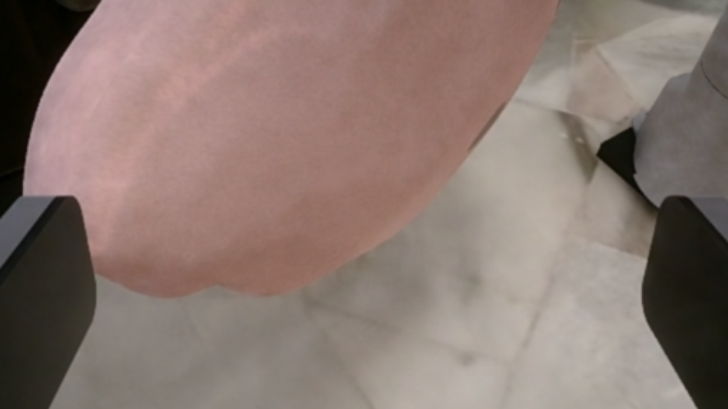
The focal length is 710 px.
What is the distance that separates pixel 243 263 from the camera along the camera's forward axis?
277mm

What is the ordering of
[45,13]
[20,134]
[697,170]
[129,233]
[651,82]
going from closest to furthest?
[129,233]
[45,13]
[20,134]
[697,170]
[651,82]

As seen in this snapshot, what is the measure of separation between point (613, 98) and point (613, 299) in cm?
27.1

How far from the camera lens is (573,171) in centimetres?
75.4

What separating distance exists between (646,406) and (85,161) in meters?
0.53

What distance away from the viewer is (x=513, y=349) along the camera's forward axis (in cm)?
62.8

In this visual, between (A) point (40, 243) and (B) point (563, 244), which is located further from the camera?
(B) point (563, 244)

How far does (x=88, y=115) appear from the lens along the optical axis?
0.738ft

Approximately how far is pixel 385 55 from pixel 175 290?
0.12 meters

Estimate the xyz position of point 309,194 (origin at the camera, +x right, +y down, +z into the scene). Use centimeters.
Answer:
(-2.1, -0.4, 27.6)

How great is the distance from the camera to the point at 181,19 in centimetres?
23.5

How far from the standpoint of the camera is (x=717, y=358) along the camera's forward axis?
0.09 metres

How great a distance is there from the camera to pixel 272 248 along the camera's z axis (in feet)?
0.92

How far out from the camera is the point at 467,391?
0.60m

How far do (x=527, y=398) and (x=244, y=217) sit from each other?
1.372 ft

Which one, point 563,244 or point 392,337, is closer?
point 392,337

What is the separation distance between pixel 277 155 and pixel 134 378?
0.41 meters

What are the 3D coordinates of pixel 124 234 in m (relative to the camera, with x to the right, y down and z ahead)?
(-0.077, 0.010, 0.227)

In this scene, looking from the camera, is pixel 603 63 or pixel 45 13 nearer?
pixel 45 13

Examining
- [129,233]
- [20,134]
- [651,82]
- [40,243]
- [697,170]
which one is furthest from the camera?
[651,82]

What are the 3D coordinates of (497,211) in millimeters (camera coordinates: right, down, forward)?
(134, 7, 719)

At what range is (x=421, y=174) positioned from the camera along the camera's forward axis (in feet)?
1.08

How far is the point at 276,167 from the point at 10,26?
37.1cm
